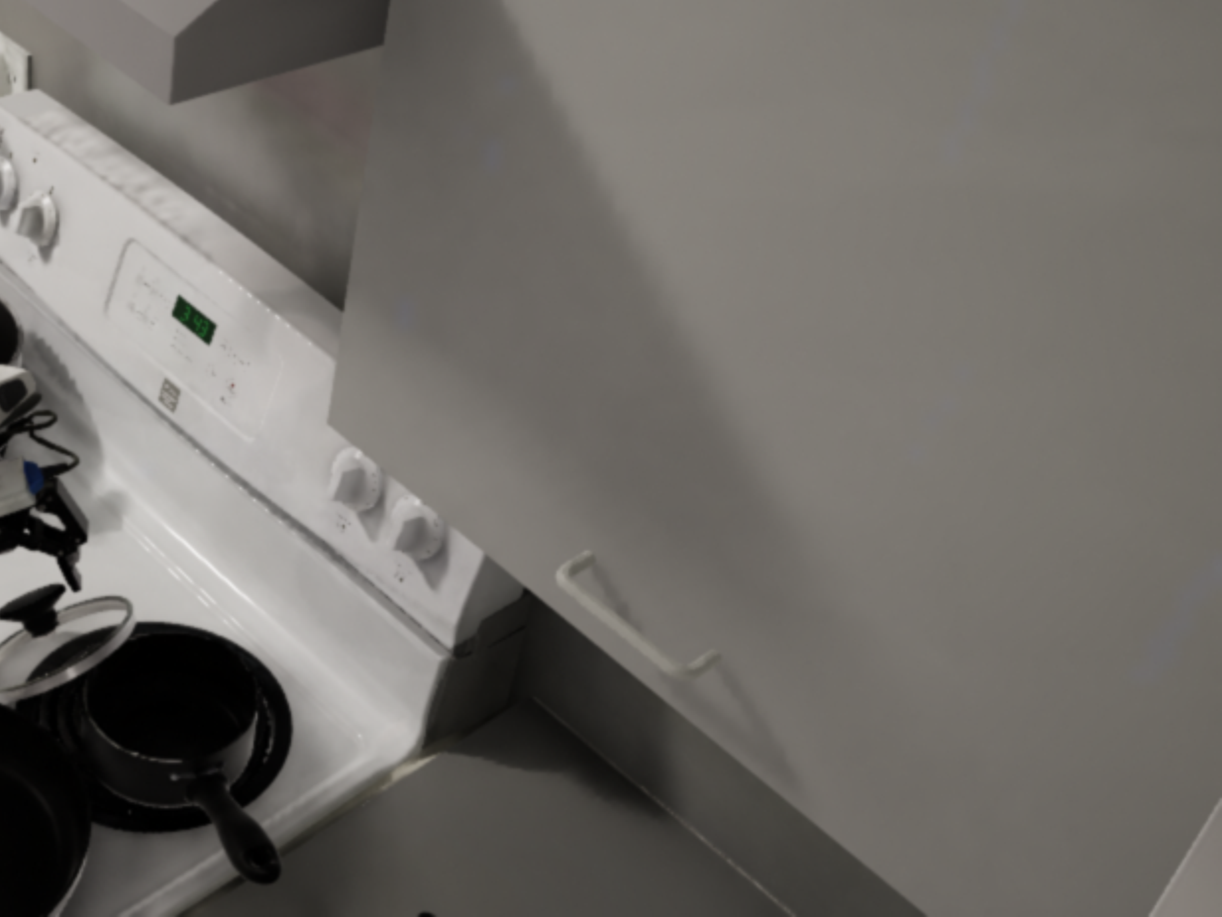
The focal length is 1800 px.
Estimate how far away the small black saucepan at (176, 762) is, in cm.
146.0
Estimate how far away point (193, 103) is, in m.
1.73
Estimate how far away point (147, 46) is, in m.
0.94
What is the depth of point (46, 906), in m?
1.38
